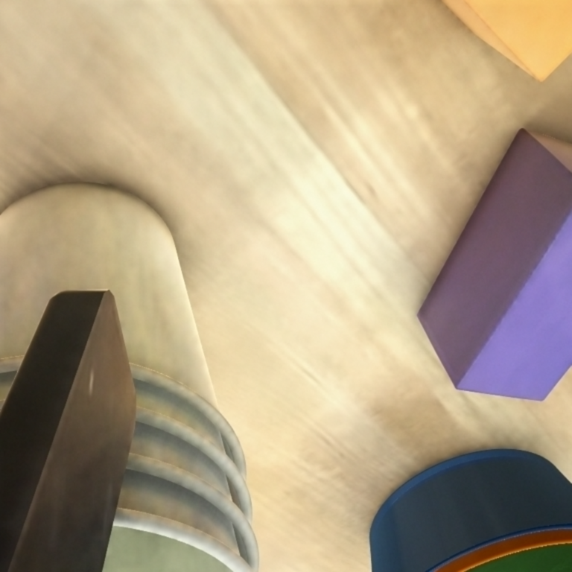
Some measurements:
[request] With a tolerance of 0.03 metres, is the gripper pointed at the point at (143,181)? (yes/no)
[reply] No.
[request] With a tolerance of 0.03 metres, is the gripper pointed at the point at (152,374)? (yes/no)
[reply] No.
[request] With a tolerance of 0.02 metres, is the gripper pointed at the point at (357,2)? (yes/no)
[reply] Yes.
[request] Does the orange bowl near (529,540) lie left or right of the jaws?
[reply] Right, as far as I can tell.
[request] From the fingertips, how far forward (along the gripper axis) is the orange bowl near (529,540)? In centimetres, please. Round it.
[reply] Estimated 7 centimetres.
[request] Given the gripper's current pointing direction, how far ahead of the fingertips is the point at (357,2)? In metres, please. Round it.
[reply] Roughly 0.12 metres ahead of the tips.
